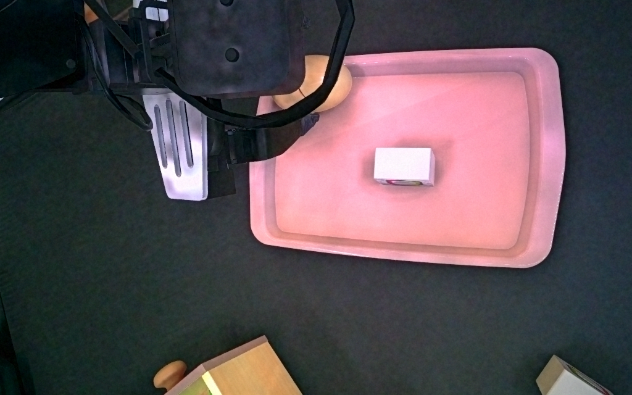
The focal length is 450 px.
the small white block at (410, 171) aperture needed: 4.3 cm
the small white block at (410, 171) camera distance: 29.3 cm
